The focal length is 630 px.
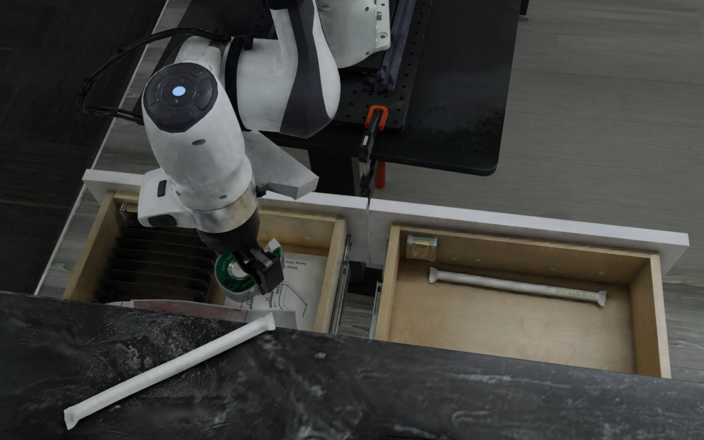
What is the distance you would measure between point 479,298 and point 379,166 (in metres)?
0.310

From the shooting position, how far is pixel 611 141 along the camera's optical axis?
1.887 meters

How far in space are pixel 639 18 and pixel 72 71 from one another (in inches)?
76.35

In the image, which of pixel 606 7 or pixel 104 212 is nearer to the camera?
pixel 104 212

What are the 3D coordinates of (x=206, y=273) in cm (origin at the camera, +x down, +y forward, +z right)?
(7.6, 89.3, -20.6)

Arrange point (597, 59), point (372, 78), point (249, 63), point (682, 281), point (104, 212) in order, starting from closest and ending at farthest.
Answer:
point (249, 63)
point (104, 212)
point (372, 78)
point (682, 281)
point (597, 59)

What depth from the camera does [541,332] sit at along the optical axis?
2.788 feet

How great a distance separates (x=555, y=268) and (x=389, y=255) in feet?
0.770

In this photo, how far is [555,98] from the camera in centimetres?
198.5

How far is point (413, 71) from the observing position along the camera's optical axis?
3.413 feet

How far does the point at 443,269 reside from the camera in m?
0.906

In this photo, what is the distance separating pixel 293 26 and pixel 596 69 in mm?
1711

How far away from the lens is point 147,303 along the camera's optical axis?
84.7cm

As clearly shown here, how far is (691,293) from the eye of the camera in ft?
5.334

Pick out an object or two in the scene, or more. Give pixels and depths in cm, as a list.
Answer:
- white wrapped stick (224, 342): 69.1 cm
- wrapped straw (508, 286): 87.5 cm

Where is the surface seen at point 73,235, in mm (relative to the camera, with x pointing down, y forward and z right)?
(46, 1805, -797)

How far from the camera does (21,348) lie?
0.711 metres

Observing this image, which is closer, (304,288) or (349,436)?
(349,436)
